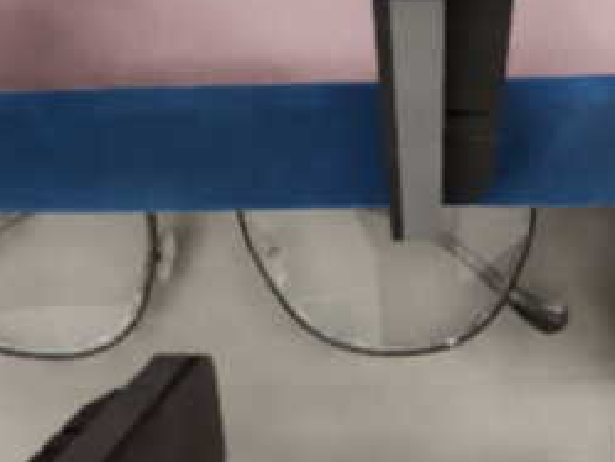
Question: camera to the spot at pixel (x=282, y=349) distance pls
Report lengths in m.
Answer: 0.137 m

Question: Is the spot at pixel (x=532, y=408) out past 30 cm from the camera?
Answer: no

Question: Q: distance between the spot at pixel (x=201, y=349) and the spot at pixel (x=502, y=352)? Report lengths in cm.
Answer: 6.2 cm

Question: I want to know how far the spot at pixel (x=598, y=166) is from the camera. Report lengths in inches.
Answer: 3.9 in

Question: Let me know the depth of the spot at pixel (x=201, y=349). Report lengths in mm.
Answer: 140 mm

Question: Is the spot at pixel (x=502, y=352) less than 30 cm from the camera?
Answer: yes

